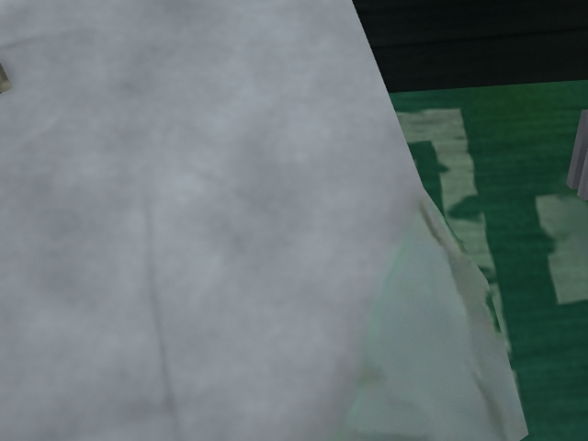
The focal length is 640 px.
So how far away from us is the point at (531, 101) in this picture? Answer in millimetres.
about 393 millimetres
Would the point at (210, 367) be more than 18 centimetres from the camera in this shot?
yes
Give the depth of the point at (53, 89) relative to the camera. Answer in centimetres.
about 38.5 centimetres
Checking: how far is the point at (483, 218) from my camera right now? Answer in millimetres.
about 365 millimetres
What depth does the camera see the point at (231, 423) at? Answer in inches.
about 12.5 inches
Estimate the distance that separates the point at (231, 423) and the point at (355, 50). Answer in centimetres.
about 23.4 centimetres
